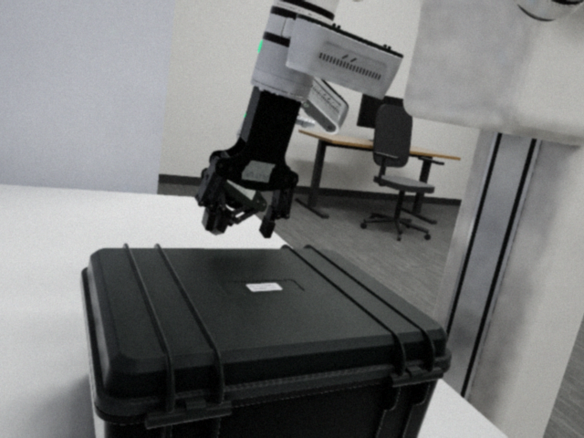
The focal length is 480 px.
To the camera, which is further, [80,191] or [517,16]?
[80,191]

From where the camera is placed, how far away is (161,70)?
3.816 feet

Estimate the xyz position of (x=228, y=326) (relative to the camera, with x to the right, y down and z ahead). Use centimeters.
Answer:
(-4.5, 7.6, 33.9)

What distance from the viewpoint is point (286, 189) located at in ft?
1.68

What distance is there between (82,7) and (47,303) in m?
0.75

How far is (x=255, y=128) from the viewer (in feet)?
1.50

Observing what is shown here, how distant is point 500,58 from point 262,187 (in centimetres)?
38.4

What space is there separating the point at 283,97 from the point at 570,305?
65.5cm

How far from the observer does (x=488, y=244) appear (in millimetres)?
852

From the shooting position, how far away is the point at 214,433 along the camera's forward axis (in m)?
0.30

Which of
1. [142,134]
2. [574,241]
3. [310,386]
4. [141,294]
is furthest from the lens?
[142,134]

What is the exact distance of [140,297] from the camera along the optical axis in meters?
0.36

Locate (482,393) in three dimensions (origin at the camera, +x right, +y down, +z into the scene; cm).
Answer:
(34.3, 31.5, 84.9)

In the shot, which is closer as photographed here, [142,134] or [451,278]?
[451,278]

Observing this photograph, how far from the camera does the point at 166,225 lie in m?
0.97

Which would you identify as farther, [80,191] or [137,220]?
[80,191]

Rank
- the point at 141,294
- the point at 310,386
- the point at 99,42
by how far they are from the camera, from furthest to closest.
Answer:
1. the point at 99,42
2. the point at 141,294
3. the point at 310,386

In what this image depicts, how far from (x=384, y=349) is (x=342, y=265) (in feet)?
0.50

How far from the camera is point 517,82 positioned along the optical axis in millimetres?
609

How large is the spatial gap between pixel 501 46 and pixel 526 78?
6.0 cm

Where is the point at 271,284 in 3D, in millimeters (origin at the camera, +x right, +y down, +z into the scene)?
(-18, 58, 428)

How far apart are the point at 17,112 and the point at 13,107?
0.045 ft

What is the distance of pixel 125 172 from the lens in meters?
1.20
